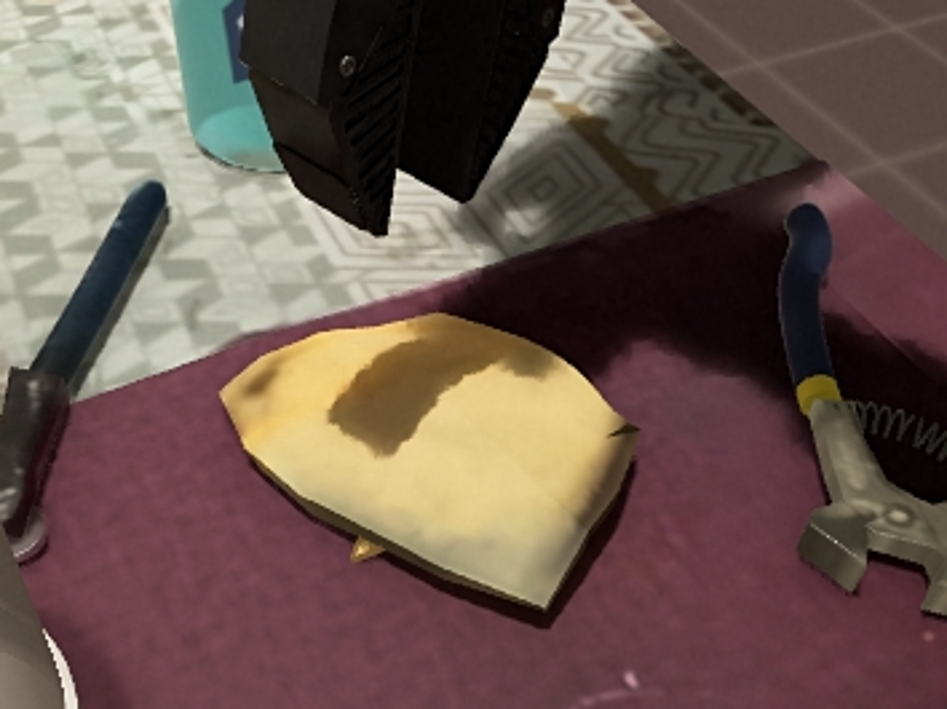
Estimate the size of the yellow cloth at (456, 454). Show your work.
Physical size ≈ 13.7 cm
Edge pixels: (226, 385), (614, 502)
Size in pixels = √((614 - 226)² + (502 - 385)²) = 405 px
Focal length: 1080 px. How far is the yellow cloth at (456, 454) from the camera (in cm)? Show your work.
Distance from the camera = focal length · physical size / size in pixels = 1080 · 13.7 / 405 = 36.5 cm
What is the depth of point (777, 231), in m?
0.46
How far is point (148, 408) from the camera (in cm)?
38.0
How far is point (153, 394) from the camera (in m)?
0.39
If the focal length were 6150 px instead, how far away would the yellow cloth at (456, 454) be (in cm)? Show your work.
Distance from the camera = focal length · physical size / size in pixels = 6150 · 13.7 / 405 = 208.0 cm
